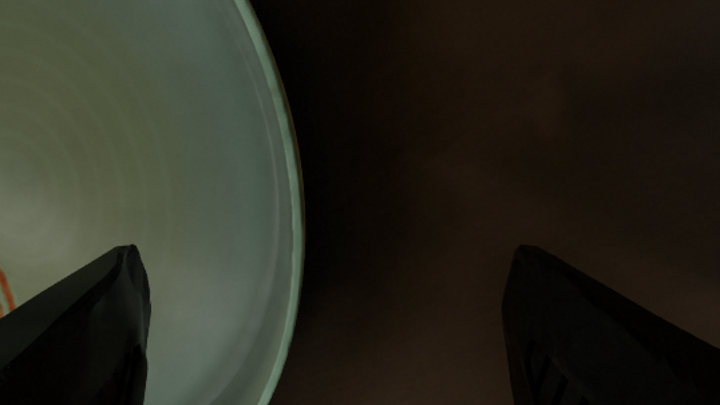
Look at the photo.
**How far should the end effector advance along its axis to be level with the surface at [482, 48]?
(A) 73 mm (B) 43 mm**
B

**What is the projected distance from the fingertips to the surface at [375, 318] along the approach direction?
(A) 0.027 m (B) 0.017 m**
A

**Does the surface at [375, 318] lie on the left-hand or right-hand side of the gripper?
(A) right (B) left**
A

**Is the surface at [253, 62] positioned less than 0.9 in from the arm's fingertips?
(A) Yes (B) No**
B

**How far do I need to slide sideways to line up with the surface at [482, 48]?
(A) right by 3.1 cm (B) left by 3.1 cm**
A

